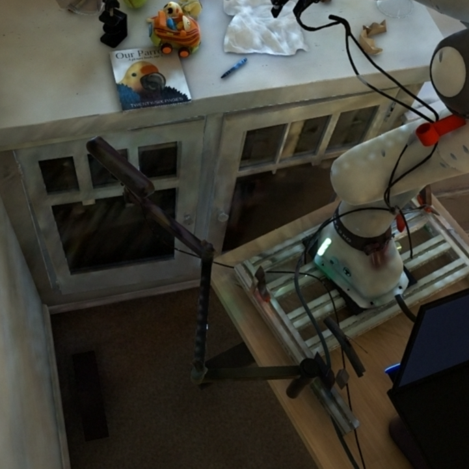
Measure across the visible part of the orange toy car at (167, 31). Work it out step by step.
Physical size: about 12.3 cm
Edge pixels: (149, 28), (200, 38)
Size in the image = sqrt((200 - 149)^2 + (38 - 28)^2) = 52 px
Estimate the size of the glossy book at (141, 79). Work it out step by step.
Physical size: about 15.9 cm
Edge pixels: (115, 83), (183, 73)
Size in the image = sqrt((183 - 115)^2 + (83 - 73)^2) = 69 px
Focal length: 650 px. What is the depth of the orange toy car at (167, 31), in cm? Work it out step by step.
Depth = focal length * physical size / size in the image = 650 * 12.3 / 52 = 153.8 cm
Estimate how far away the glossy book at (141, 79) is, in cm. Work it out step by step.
Depth = focal length * physical size / size in the image = 650 * 15.9 / 69 = 149.8 cm
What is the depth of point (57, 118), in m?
1.438
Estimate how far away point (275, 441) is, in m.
2.129
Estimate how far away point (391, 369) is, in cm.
113.4
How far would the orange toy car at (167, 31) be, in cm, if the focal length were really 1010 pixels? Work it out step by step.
Depth = focal length * physical size / size in the image = 1010 * 12.3 / 52 = 238.9 cm
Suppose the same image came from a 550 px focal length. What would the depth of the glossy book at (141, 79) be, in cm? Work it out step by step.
Depth = focal length * physical size / size in the image = 550 * 15.9 / 69 = 126.7 cm
